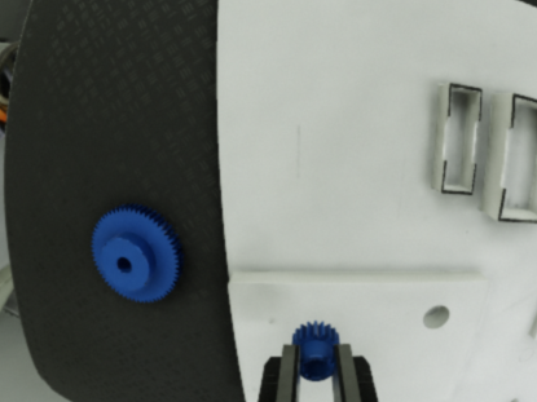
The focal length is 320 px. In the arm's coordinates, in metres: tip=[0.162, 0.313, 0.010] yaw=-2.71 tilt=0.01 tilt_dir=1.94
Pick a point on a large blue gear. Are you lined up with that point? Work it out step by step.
Large blue gear: at (144, 274)
Going straight down, the gripper lands at: (314, 307)
Error right in the image ≈ -0.095 m
Error up in the image ≈ 0.018 m
Image right, in the arm's axes = (cos(yaw), sin(yaw)) = (cos(-2.71), sin(-2.71)) = (-0.908, -0.418)
Image up, in the arm's axes = (-sin(yaw), cos(yaw)) = (0.418, -0.908)
Move = error right × image right + error up × image up = -0.095 × (-0.908, -0.418) + 0.018 × (0.418, -0.908) = (0.094, 0.023) m
Goal = tip + move = (0.162, 0.313) + (0.094, 0.023) = (0.256, 0.336) m
Length of the move = √(0.094² + 0.023²) = 0.097 m
Lined up (within 0.02 m)? 0.097 ≥ 0.02, so no
